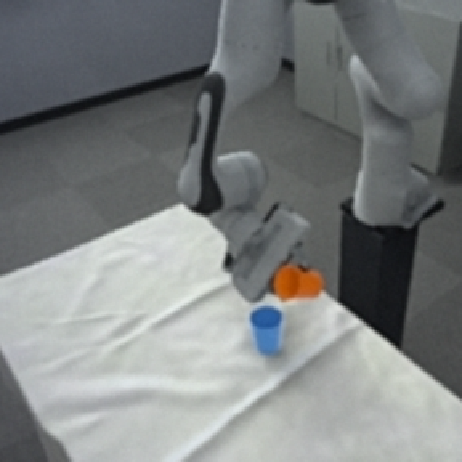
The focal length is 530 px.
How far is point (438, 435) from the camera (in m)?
0.895
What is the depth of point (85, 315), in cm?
113.3
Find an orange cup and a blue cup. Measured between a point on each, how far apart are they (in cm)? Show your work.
Orange cup: pixel (289, 287), depth ≈ 103.1 cm
Blue cup: pixel (263, 316), depth ≈ 103.9 cm
Gap across the image ≈ 7.7 cm
Depth gap = 103.9 − 103.1 = 0.8 cm
Total distance = √(gap across the image² + depth gap²) = √(7.7² + 0.8²) = 7.7 cm
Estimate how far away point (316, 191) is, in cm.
283.1
